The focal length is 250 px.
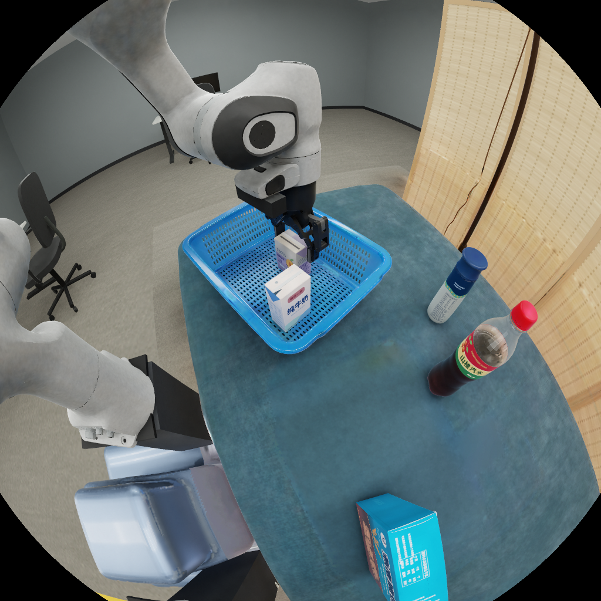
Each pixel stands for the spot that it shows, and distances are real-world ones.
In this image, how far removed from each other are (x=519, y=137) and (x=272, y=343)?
1188 millimetres

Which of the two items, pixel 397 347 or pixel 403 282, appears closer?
pixel 397 347

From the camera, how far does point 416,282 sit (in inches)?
20.22

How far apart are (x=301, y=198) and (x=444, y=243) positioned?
46.4 cm

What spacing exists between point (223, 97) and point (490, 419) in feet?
2.081

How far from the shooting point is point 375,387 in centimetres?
38.7

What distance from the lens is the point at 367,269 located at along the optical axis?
458 millimetres

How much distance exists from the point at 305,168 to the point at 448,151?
1128 mm

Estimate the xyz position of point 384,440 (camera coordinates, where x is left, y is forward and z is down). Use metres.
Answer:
(-0.134, 0.333, 0.223)

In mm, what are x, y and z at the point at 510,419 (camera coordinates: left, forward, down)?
(-414, 317, 234)

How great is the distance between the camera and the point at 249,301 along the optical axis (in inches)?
19.26

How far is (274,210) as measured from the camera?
0.312 metres

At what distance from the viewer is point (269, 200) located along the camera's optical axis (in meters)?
0.305

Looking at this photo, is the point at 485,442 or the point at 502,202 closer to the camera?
the point at 485,442

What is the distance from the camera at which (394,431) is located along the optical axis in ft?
1.117

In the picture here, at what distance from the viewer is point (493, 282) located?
98.6 cm

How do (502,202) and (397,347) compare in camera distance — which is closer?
(397,347)
